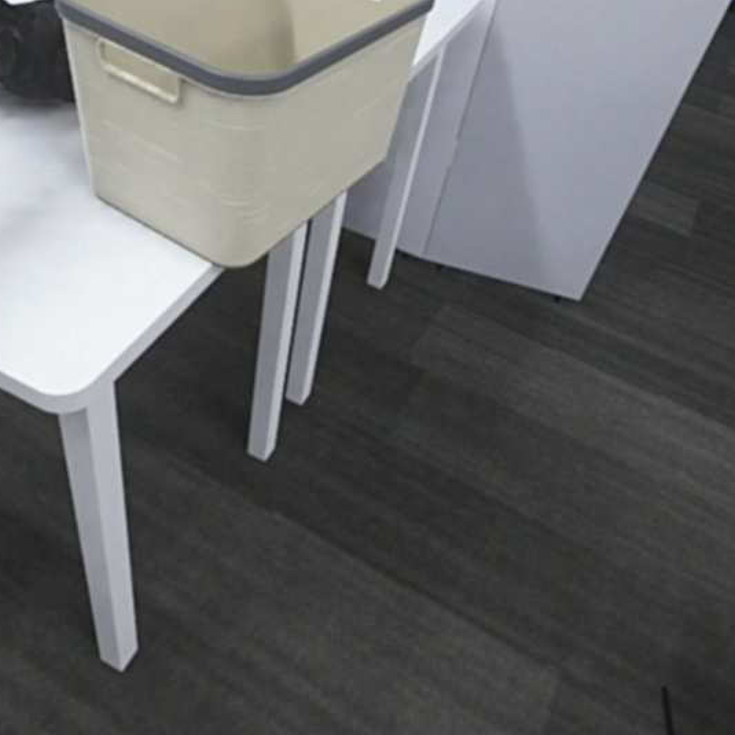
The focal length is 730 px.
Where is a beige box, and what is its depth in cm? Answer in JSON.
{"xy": [271, 132], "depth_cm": 62.9}
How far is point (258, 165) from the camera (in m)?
0.646
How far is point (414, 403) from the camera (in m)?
1.613
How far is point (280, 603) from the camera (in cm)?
124.0
